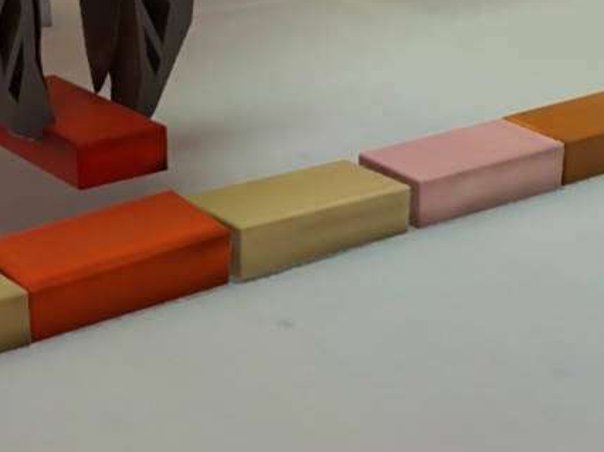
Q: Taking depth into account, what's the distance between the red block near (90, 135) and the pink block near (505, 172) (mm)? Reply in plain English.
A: About 120 millimeters apart.
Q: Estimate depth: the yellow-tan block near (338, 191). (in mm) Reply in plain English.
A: 474 millimeters from the camera.
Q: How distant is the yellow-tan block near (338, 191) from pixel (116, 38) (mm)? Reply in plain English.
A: Best guess: 73 millimeters.
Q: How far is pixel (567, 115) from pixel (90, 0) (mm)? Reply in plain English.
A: Roughly 150 millimeters.
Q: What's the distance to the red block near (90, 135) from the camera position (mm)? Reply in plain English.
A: The red block near (90, 135) sits about 460 millimeters away.
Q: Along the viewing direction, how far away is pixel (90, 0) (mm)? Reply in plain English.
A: Roughly 488 millimeters.
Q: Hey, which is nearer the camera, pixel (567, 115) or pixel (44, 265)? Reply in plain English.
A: Pixel (44, 265), by the look of it.
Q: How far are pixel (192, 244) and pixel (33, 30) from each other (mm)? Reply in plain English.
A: Straight line: 71 millimeters.
